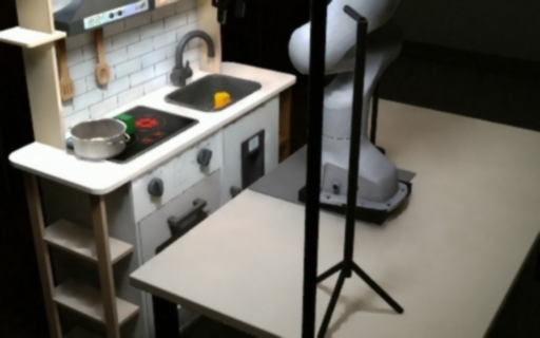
Comparing the point at column 210, row 38 with the wooden slotted spatula at column 65, row 91, the object at greater depth is the point at column 210, row 38.
Comparing the tap spout at column 196, row 32 with the steel pot at column 89, row 134, the object at greater depth is the tap spout.
Comparing the point at column 292, row 1 with the wooden spoon at column 101, row 72, the object at greater depth is the point at column 292, row 1.
Comparing the point at column 80, row 18 with the point at column 245, row 185, the object at greater depth is the point at column 245, row 185.
Comparing the point at column 64, row 167 with the point at column 199, row 62, the object at greater depth is the point at column 199, row 62.
The point at column 438, row 182 is at a depth of 1.74 m.
The 3D distance between the wooden slotted spatula at column 65, row 91 and the steel pot at column 89, row 134 comes to 0.11 m.
